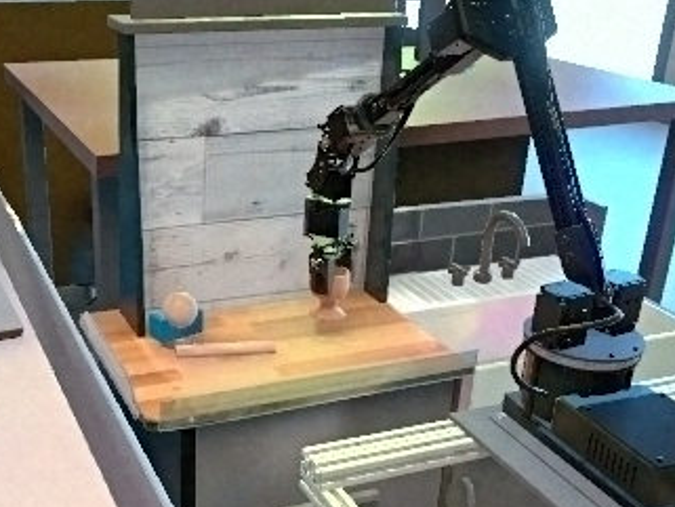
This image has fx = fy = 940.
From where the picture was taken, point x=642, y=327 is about 1.349 m away.
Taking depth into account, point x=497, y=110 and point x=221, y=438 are 0.853 m apart.
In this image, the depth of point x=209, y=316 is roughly 1.198 m.
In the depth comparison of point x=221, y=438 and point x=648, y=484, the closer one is point x=648, y=484.
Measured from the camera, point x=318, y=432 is 1.065 m away.
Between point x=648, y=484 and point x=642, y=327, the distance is 0.671 m.
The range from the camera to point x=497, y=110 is 1.631 m.
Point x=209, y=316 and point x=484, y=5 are 0.544 m apart.
